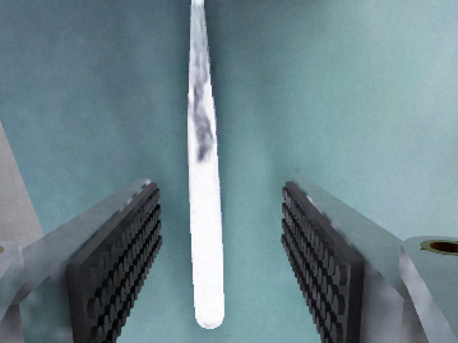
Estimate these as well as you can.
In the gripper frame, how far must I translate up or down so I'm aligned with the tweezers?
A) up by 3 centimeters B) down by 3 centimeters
A
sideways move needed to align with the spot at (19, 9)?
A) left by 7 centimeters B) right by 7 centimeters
A
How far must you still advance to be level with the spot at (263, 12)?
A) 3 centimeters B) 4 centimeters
A
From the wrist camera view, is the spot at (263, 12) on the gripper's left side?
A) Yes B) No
B
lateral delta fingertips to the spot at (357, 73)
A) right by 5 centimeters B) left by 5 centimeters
A
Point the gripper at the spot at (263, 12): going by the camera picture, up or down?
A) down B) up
B
